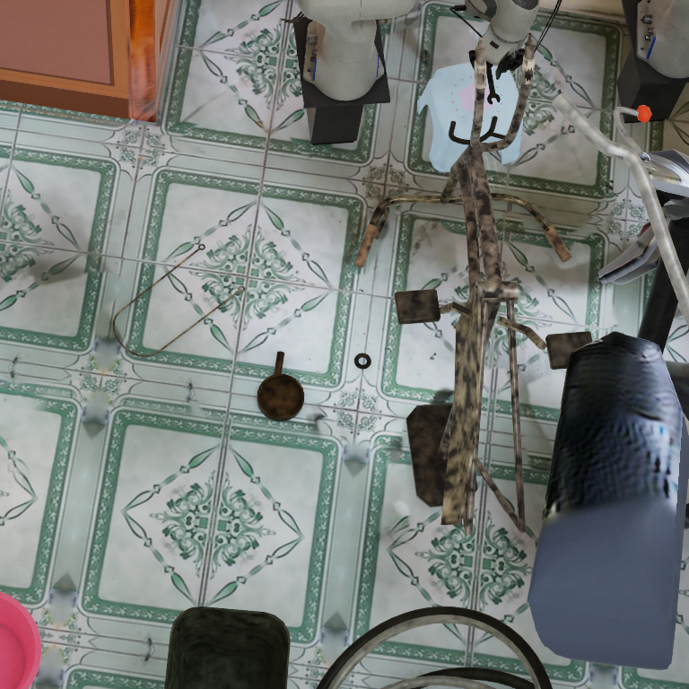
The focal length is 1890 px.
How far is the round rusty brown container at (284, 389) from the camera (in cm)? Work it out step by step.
Physical size ≈ 10.3 cm
Opposite edges: (264, 379), (304, 400)
Size in the image = √((304 - 264)² + (400 - 379)²) = 45 px
Depth = focal length × physical size / size in the image = 1890 × 10.3 / 45 = 432.6 cm
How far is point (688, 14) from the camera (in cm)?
420.1
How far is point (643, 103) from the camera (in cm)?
463.3
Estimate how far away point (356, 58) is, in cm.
418.5
